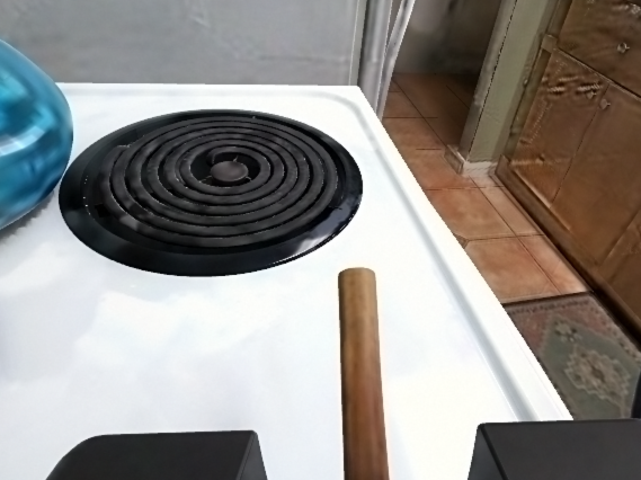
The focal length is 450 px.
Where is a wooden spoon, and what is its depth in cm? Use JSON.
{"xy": [361, 356], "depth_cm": 15.0}
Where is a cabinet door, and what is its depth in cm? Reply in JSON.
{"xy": [616, 176], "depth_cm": 148.4}
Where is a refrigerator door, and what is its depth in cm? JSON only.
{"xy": [376, 33], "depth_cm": 75.3}
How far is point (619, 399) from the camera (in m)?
1.293
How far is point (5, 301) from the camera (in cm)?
26.9
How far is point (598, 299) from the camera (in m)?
1.606
